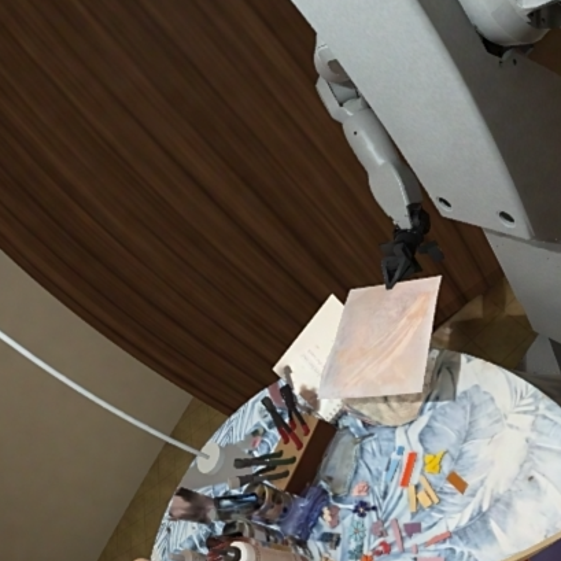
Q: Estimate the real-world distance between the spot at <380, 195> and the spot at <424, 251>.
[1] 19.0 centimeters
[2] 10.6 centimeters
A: 1
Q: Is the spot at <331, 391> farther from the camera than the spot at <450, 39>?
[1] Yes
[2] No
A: 1
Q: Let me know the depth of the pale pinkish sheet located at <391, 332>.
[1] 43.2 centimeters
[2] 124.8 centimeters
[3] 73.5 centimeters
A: 3
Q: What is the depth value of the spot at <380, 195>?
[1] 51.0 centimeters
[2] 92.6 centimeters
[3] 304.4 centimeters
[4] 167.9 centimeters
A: 2
